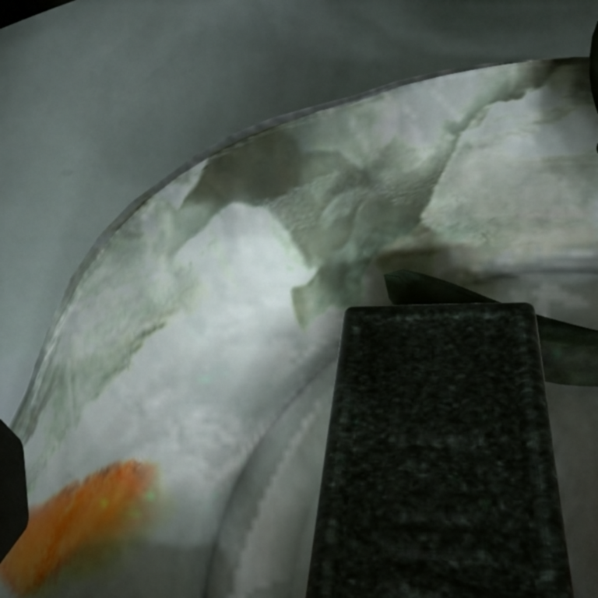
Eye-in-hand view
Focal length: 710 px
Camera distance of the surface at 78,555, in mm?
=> Roughly 165 millimetres.
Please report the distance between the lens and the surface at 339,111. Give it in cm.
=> Close to 19.7 centimetres.
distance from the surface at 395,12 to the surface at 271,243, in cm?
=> 24.7 centimetres
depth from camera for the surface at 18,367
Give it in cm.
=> Approximately 26.5 centimetres.
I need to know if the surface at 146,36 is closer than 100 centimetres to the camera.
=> Yes
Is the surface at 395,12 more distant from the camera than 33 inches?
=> No
